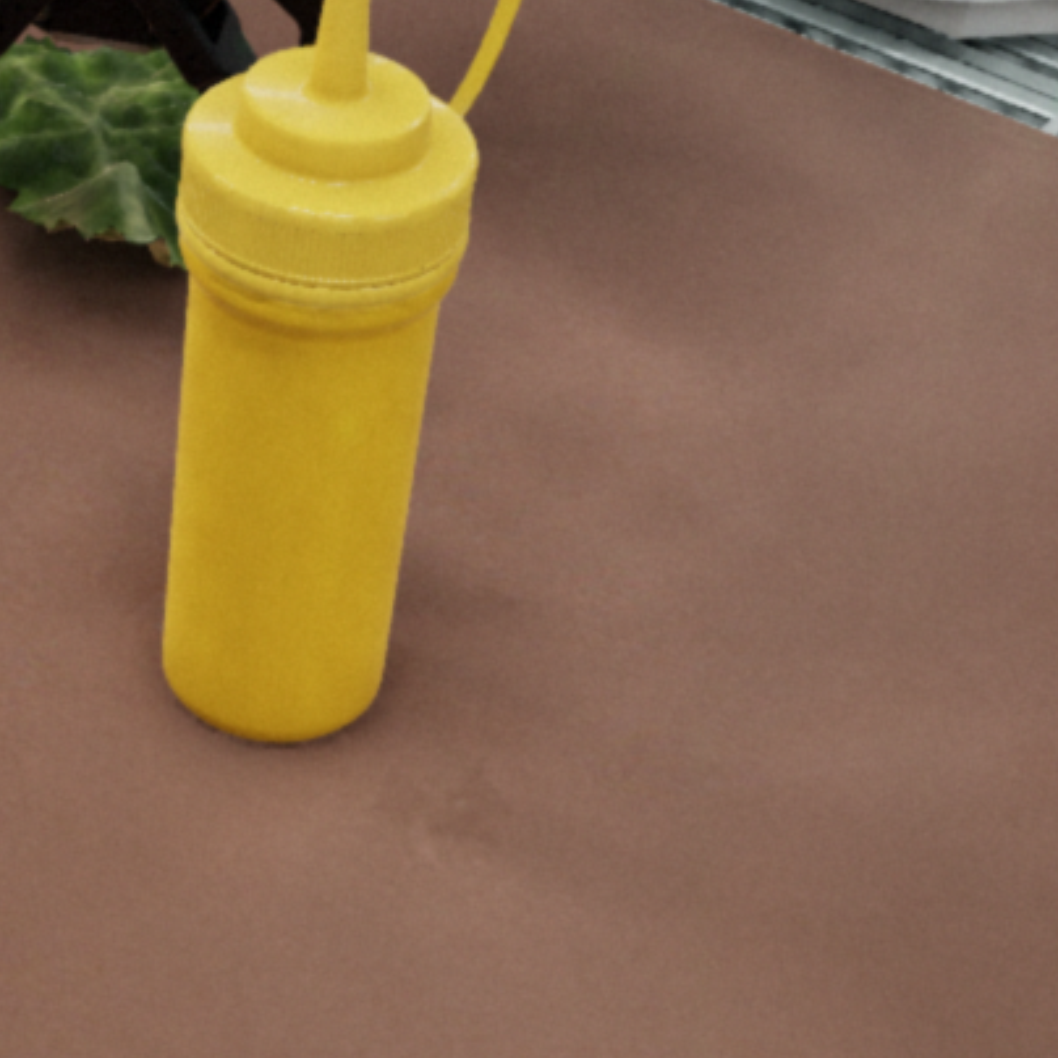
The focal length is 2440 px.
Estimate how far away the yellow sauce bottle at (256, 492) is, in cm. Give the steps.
True span ≈ 5.7 cm
Edge pixels: (175, 483), (408, 509)
Span in pixels = sqrt((408 - 175)^2 + (509 - 483)^2) = 234 px
Depth = focal length * true span / span in pixels = 2440 * 5.7 / 234 = 59.4 cm
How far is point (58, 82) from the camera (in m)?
0.844
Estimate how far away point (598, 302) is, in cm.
79.4
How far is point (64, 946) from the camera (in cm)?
57.0
